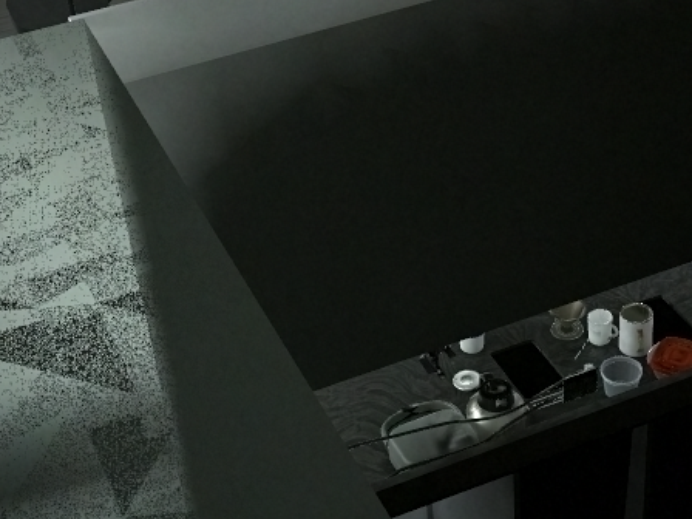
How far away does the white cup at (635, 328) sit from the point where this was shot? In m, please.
About 4.24 metres

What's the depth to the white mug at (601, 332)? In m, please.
About 4.32 metres

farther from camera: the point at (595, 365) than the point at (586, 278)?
Yes

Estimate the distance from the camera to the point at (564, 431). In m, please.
About 3.98 metres

